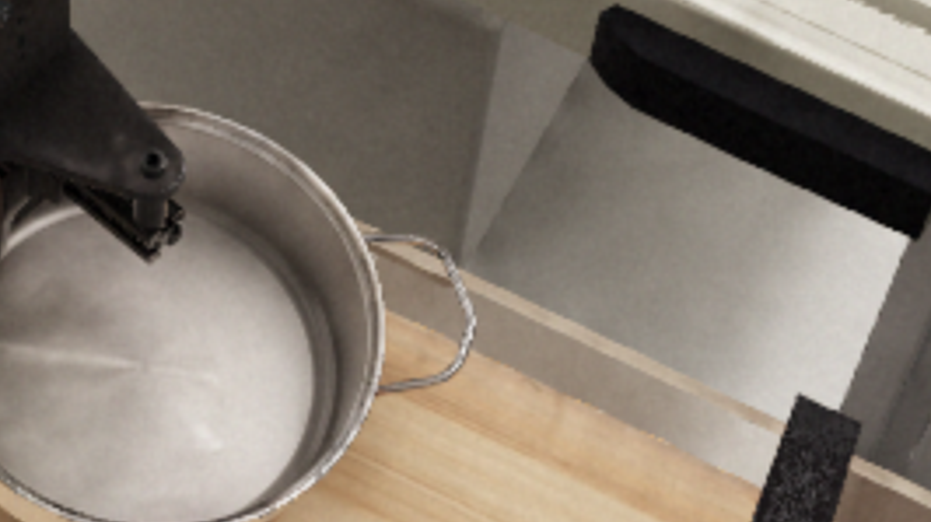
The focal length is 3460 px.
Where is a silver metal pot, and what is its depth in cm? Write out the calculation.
Position in the image: (166, 450)
Endpoints: (18, 518), (253, 130)
Span in the image = √((253 - 18)² + (518 - 130)²) = 454 px
Physical span ≈ 9.8 cm
Depth = focal length · physical span / span in the image = 3460 · 9.8 / 454 = 74.7 cm
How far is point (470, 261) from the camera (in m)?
1.177
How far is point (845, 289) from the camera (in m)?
1.193
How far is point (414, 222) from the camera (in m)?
1.141
